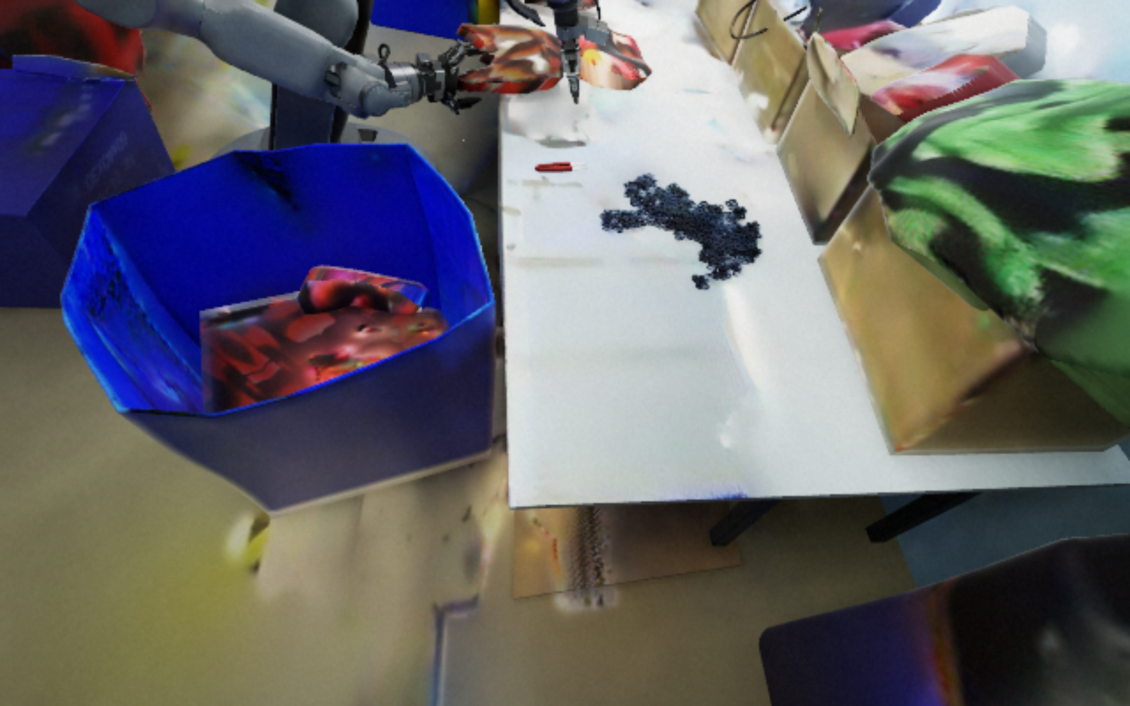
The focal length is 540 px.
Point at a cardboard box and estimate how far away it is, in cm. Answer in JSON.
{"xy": [779, 67], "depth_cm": 111.9}
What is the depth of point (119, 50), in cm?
169.2
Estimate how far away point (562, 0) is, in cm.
99.2
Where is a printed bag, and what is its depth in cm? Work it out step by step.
Pixel: (401, 295)
Edge pixels: (300, 290), (428, 290)
Size in the image = 428 - 300 = 128 px
Actual size ≈ 22.9 cm
Distance = focal length * actual size / size in the image = 540 * 22.9 / 128 = 96.6 cm
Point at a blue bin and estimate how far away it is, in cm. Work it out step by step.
Pixel: (435, 406)
Edge pixels: (235, 150), (333, 502)
Size in the image = sqrt((333 - 235)^2 + (502 - 150)^2) = 365 px
Actual size ≈ 67.7 cm
Distance = focal length * actual size / size in the image = 540 * 67.7 / 365 = 100.2 cm
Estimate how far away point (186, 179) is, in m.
0.868
